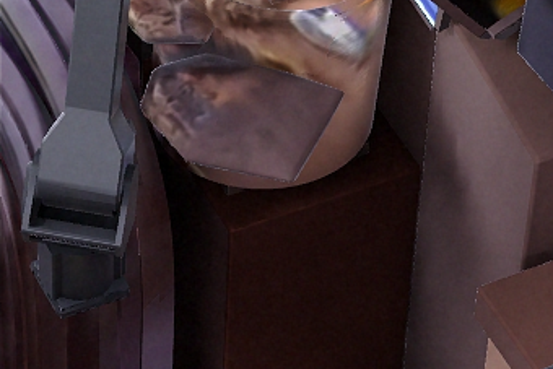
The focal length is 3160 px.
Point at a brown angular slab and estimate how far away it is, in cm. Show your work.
Location: (209, 129)
Opposite edges: (144, 94), (320, 137)
Apparent size = √((320 − 144)² + (137 − 94)²) = 181 px
Real size ≈ 16.6 cm
Distance = focal length × real size ÷ apparent size = 3160 × 16.6 ÷ 181 = 289.8 cm
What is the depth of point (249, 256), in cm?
302.5
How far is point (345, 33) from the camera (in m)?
2.885
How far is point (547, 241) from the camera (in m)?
2.838
